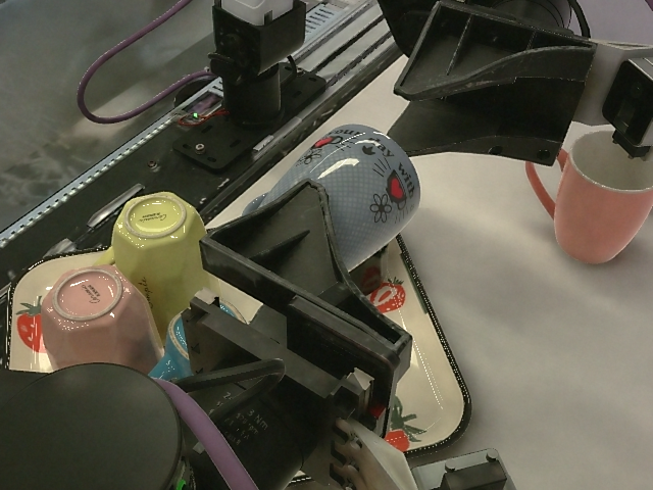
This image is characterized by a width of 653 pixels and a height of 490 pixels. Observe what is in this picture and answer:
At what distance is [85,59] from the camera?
3.019 ft

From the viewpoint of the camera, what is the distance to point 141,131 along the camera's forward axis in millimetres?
827

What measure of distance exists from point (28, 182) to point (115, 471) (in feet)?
2.055

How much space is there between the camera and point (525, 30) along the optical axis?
444 mm

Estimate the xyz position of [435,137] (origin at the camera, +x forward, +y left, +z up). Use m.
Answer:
(0.459, -0.067, 0.066)

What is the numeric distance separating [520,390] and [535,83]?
0.858ft

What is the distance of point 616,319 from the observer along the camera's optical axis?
65.9cm

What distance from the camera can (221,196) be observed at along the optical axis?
0.771 m

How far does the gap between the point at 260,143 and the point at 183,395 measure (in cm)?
60.2

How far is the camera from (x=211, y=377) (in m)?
0.256

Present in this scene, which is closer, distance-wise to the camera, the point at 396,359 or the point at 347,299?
the point at 396,359

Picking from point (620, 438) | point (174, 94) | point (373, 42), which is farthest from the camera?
point (373, 42)

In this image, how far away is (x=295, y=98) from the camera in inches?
33.82

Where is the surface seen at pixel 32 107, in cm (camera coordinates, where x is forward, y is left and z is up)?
(85.3, 33.6, 15.6)

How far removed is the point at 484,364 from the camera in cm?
62.4

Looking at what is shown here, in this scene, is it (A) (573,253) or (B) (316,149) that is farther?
(A) (573,253)

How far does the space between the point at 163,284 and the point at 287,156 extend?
0.900ft

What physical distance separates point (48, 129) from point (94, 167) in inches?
3.57

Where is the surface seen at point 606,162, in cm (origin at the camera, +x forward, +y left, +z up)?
(69.6, -26.0, 7.6)

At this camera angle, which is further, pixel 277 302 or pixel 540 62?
pixel 540 62

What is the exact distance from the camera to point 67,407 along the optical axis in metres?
0.219

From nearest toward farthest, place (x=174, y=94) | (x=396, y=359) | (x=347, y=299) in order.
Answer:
(x=396, y=359) → (x=347, y=299) → (x=174, y=94)

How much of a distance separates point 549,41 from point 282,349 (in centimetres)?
26.2
